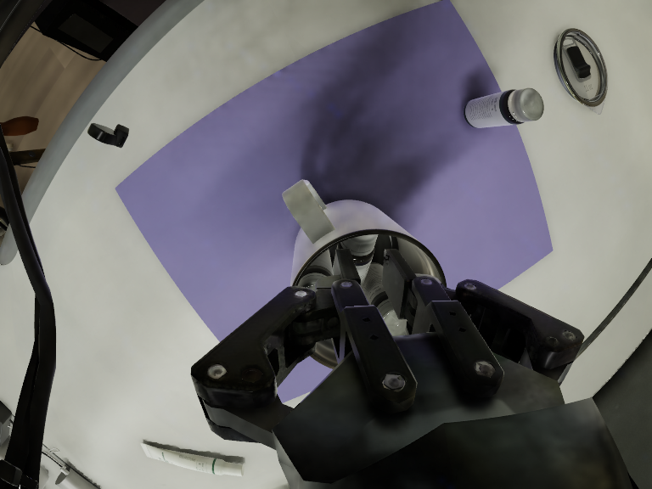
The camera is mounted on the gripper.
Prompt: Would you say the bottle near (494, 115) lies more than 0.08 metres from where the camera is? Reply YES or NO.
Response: YES.

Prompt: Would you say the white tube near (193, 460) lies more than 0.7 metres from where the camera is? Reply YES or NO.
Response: NO.

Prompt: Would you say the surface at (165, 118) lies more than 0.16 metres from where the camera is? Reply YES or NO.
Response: YES.

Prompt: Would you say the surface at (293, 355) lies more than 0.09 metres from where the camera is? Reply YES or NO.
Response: YES.

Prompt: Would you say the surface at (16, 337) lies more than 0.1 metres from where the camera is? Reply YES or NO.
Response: YES.

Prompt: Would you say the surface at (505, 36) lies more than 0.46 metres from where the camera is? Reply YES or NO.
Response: NO.

